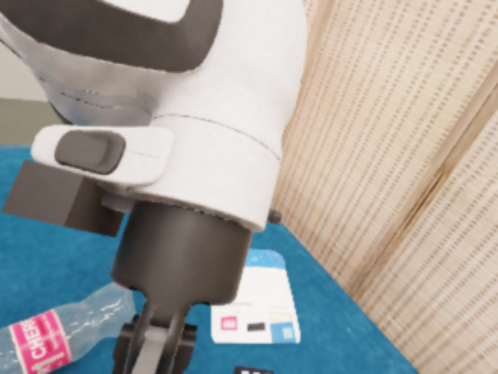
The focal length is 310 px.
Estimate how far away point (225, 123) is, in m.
0.172
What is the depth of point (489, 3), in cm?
54.4
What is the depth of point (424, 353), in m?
0.737
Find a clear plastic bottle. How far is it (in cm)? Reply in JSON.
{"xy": [35, 353], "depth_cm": 29.5}
